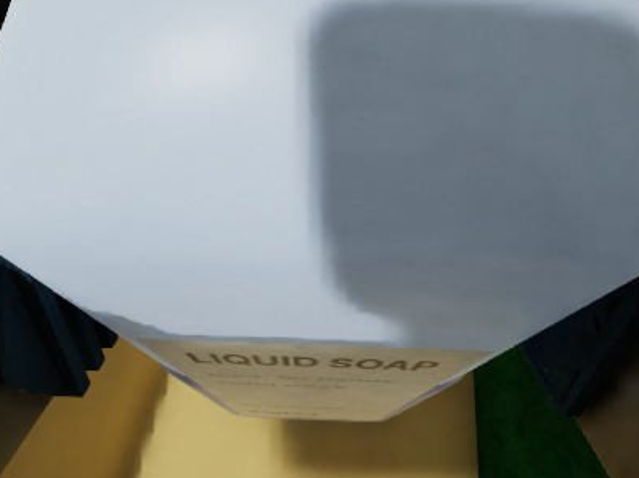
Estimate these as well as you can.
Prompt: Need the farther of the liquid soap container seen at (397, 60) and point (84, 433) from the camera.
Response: point (84, 433)

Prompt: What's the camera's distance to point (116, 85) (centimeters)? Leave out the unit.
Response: 2.4

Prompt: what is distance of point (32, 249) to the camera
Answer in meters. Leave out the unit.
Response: 0.030

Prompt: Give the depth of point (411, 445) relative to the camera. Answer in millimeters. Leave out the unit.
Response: 162

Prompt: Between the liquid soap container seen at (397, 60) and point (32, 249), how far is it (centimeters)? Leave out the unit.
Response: 3.1

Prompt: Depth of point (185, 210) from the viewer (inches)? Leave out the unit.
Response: 1.1

